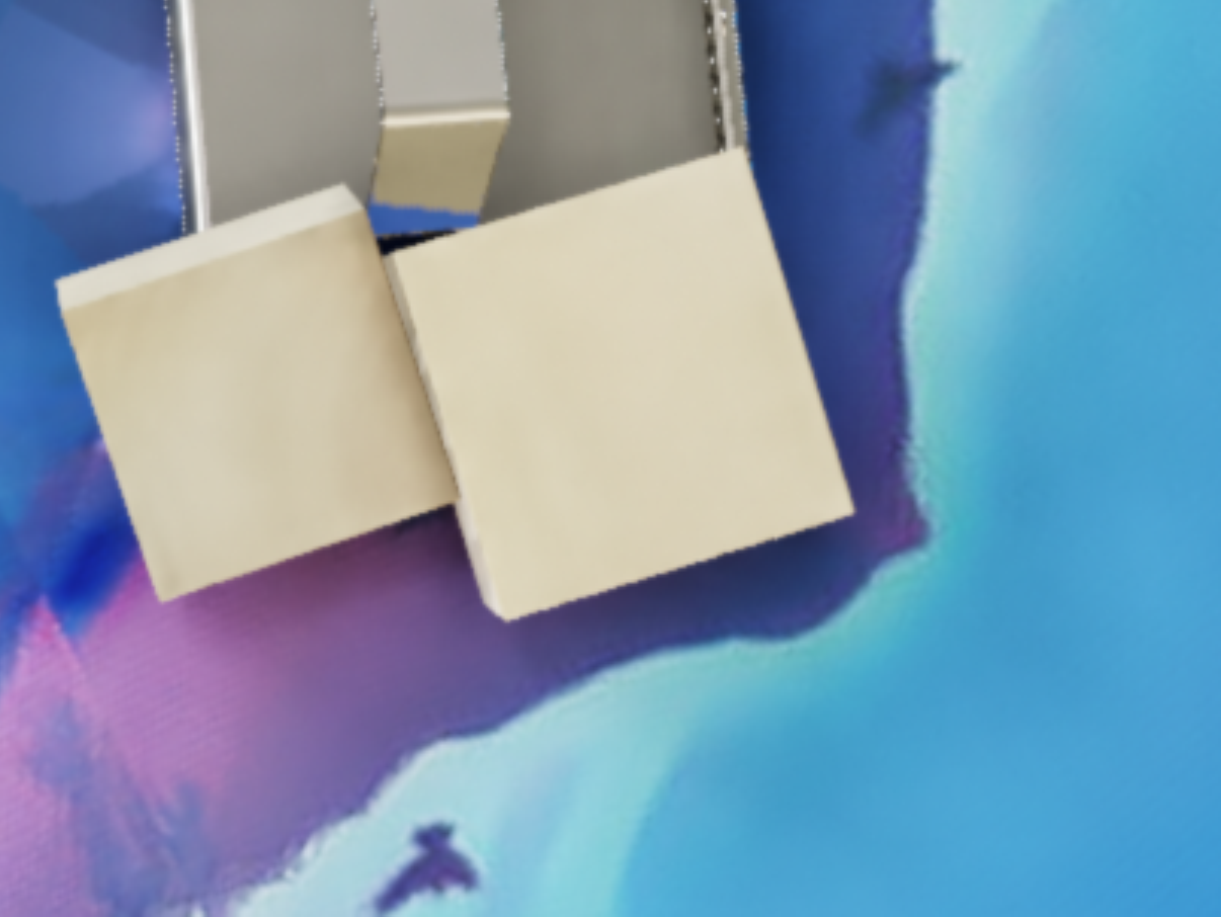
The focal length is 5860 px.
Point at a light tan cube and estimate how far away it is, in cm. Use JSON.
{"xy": [274, 353], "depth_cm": 93.2}
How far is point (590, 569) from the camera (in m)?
0.92
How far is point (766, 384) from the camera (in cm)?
92.5
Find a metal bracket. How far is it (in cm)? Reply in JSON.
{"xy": [408, 4], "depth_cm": 91.8}
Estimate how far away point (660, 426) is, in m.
0.92
